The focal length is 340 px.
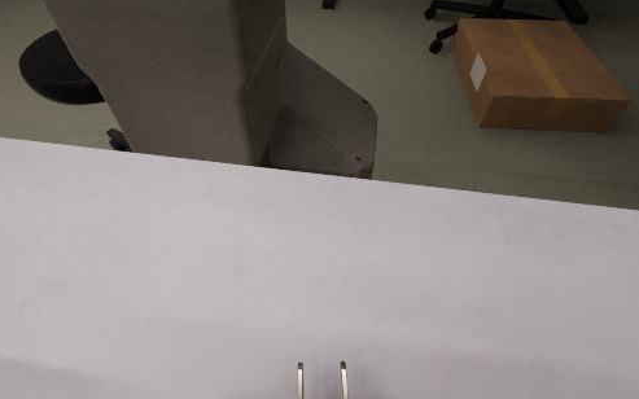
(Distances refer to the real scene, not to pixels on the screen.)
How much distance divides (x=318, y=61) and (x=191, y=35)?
1.39 m

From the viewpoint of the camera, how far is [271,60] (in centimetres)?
44.2

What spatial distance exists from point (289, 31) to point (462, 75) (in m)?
0.88

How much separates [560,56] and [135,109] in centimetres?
156.5

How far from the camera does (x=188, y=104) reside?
1.184 feet

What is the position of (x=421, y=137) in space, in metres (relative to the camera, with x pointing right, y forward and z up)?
(0.362, 1.256, 0.215)

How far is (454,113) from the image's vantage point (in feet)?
4.45

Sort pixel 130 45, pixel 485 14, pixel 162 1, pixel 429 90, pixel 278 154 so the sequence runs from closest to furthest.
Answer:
pixel 162 1 → pixel 130 45 → pixel 278 154 → pixel 429 90 → pixel 485 14

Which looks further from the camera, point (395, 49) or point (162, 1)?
point (395, 49)

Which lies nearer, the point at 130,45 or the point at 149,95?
the point at 130,45

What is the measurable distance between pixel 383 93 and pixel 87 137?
1147 mm

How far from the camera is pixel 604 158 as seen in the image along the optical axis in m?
1.20

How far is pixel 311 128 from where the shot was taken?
60.6 centimetres

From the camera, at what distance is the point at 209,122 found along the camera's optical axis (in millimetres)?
375

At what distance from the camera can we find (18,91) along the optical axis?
1412 millimetres

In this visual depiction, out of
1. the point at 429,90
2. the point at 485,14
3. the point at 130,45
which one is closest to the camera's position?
the point at 130,45

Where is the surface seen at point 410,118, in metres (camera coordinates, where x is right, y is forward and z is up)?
(0.338, 1.331, 0.302)

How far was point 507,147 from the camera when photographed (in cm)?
123.2

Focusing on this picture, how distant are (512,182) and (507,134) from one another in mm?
248

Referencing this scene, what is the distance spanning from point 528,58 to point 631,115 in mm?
448

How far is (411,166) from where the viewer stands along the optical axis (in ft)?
3.80

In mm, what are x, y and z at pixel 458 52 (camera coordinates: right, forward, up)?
(603, 1575, 640)

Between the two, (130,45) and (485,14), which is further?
(485,14)
